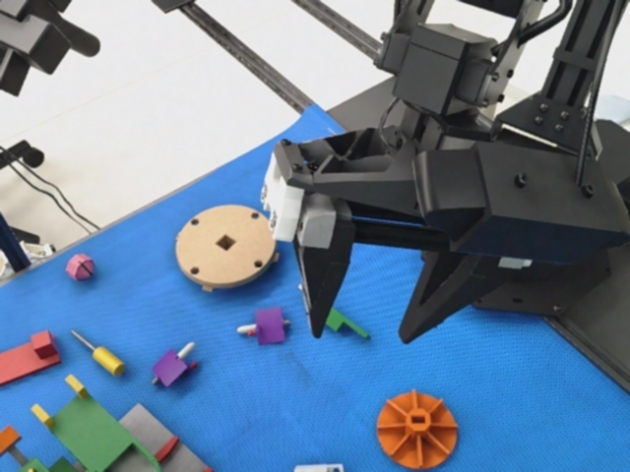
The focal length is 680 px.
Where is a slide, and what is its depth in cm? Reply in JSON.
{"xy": [19, 358], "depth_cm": 71.0}
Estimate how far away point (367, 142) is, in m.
0.360
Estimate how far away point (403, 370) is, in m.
0.694
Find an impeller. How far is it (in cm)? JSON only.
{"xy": [402, 430], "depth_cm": 64.8}
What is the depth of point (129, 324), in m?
0.739
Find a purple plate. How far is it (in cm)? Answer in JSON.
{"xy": [270, 331], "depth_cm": 71.9}
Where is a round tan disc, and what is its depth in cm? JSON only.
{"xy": [207, 259], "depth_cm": 75.8}
